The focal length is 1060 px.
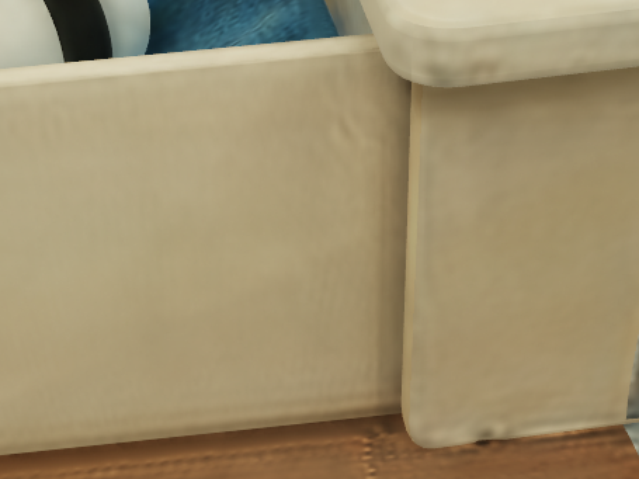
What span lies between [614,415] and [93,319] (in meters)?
0.106

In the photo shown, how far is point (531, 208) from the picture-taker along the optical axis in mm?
179

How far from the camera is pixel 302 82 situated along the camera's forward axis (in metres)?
0.169

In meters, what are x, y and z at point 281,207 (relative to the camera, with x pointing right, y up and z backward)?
(-0.007, 0.006, -0.185)

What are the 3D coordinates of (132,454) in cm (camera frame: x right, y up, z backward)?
(-3.8, -4.4, -21.7)

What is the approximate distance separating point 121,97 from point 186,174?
1.8cm

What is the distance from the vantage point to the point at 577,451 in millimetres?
215

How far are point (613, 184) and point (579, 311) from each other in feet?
0.093

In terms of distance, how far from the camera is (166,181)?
0.178m

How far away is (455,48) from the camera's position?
146 millimetres

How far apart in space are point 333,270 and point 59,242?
0.050 m

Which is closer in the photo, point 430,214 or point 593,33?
point 593,33

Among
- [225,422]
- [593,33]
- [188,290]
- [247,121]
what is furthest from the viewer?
[225,422]

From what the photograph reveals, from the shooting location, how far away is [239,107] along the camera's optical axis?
17.1 cm

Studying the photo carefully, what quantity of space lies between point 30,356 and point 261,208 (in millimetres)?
55

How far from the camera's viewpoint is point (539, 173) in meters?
0.174

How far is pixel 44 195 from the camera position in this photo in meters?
0.177

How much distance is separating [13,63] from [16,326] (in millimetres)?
59

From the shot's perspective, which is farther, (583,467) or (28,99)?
(583,467)

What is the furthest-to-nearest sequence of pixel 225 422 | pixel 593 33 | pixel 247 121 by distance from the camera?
1. pixel 225 422
2. pixel 247 121
3. pixel 593 33

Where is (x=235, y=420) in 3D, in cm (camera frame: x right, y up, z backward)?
(-1.7, -3.7, -21.8)

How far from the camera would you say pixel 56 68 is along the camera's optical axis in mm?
167
